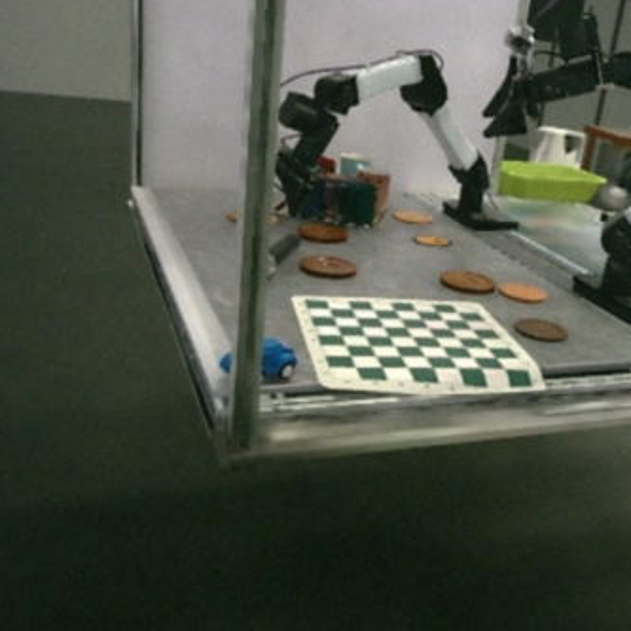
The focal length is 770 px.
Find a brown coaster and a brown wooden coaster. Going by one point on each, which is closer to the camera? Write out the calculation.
Brown coaster: at (523, 324), depth: about 128.9 cm
Brown wooden coaster: at (482, 281), depth: about 147.9 cm
Depths: 128.9 < 147.9
Answer: brown coaster
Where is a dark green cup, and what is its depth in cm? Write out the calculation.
Position in the image: (362, 196)
Edges: (339, 200), (376, 205)
Apparent size = sqrt((376 - 339)^2 + (205 - 200)^2) = 37 px
Actual size: about 8.6 cm
Distance from the camera = focal length * actual size / apparent size = 770 * 8.6 / 37 = 179.0 cm
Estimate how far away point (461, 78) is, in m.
2.16
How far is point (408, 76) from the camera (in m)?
1.64
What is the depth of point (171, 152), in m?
1.92
